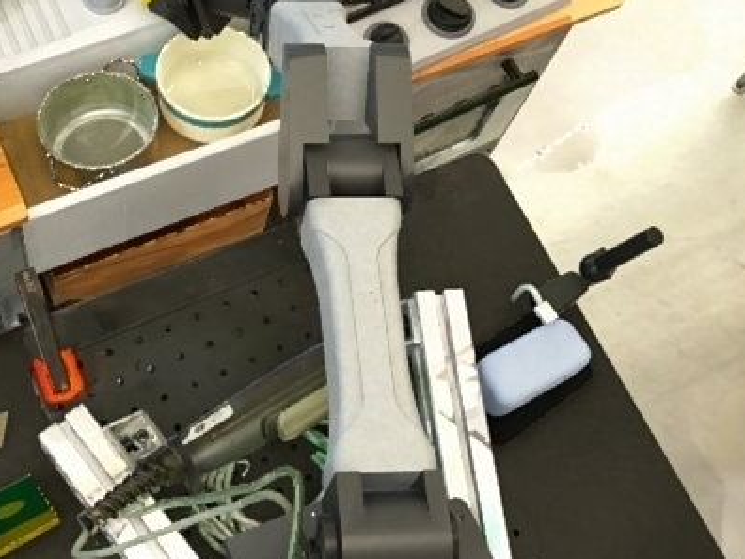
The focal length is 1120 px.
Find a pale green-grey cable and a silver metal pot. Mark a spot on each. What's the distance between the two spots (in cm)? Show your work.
Pale green-grey cable: pixel (183, 524), depth ≈ 72.2 cm
Silver metal pot: pixel (108, 108), depth ≈ 126.9 cm
Gap in the image plane ≈ 33.3 cm
Depth gap = 126.9 − 72.2 = 54.7 cm
Straight-line distance = √(gap in the image plane² + depth gap²) = √(33.3² + 54.7²) = 64.0 cm
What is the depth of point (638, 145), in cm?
186.8
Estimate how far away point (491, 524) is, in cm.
81.4
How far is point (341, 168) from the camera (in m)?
0.789
